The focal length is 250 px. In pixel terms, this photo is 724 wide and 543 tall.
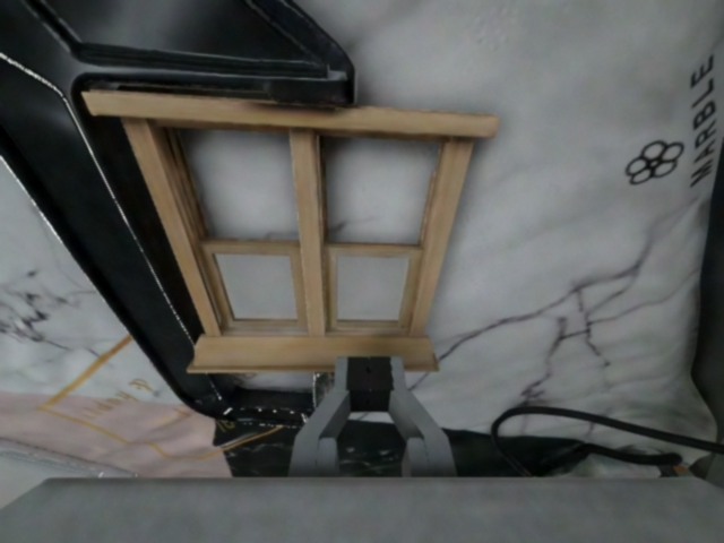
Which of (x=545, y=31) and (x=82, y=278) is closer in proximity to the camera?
(x=545, y=31)

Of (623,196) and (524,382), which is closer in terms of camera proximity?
(623,196)

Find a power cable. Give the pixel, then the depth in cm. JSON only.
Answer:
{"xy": [636, 428], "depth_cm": 19.2}

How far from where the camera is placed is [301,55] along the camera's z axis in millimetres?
82

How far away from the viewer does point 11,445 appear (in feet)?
0.924

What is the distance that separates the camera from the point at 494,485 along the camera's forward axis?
0.068m

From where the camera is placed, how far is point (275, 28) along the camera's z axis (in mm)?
78

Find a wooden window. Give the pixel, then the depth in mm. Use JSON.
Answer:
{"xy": [347, 289], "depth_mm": 148}

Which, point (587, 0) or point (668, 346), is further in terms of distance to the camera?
point (668, 346)

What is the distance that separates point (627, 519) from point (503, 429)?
10.06 inches

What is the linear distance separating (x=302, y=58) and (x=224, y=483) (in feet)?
0.422

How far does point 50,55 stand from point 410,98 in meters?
0.121

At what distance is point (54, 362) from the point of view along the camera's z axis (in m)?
0.199

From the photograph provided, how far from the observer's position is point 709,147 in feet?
0.369

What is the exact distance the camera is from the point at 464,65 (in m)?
0.096

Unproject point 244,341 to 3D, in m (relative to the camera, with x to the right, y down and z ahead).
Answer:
(-0.073, 0.043, 0.157)

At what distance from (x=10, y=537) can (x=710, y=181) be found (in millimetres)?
282

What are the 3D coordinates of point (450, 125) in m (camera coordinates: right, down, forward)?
(0.032, -0.053, 0.091)

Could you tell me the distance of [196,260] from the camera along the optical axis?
127 mm
